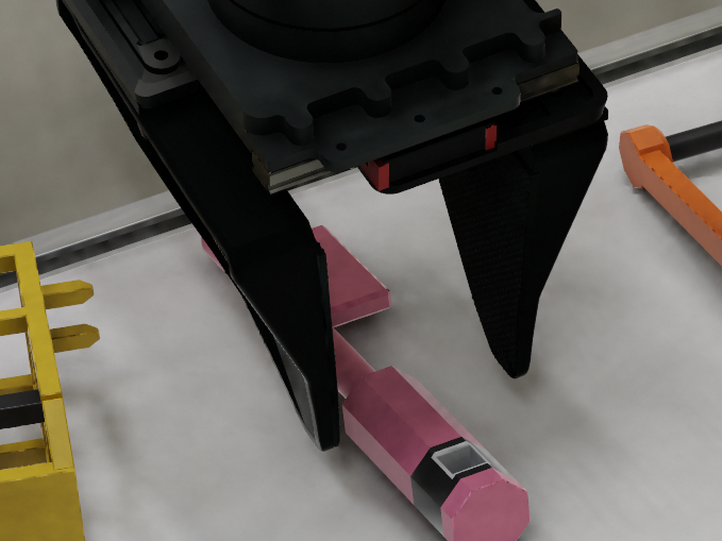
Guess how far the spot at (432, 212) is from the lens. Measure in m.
1.38
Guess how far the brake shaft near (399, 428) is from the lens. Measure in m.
1.27
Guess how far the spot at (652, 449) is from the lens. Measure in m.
1.29
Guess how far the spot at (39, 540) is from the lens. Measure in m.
1.25
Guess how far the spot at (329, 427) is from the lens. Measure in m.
1.27
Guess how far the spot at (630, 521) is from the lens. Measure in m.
1.26
